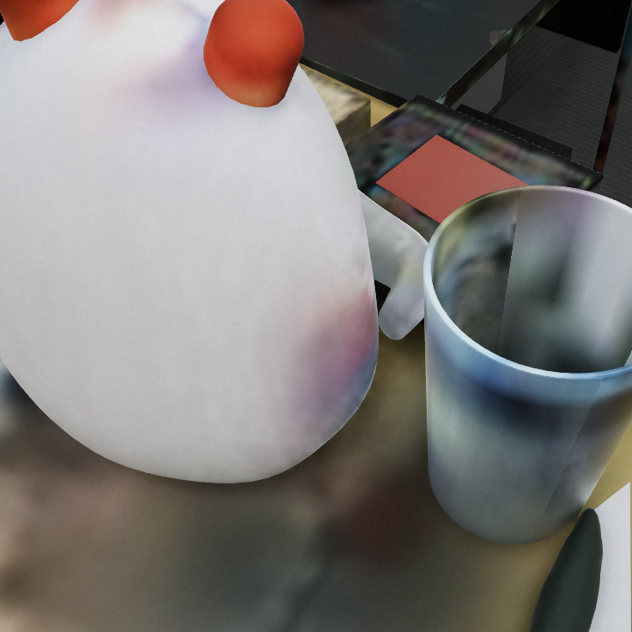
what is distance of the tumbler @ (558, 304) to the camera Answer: Estimated at 38.7 centimetres.
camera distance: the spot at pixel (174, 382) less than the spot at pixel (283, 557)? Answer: yep
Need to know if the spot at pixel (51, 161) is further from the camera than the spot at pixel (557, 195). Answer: nope
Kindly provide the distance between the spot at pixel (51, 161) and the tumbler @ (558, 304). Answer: About 20.0 centimetres, straight-line.
